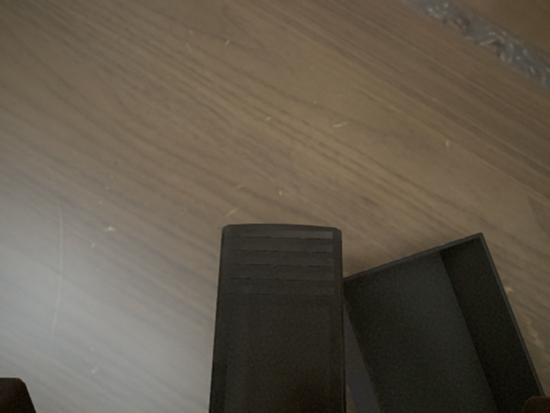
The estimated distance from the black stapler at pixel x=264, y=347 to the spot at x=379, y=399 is 11.3 cm.
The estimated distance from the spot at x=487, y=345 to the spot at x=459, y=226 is 6.9 cm.
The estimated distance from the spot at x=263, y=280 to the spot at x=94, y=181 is 17.0 cm.
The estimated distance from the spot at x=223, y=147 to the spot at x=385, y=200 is 9.9 cm.
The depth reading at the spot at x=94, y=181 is 30.5 cm.
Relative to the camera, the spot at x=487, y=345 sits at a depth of 29.4 cm.
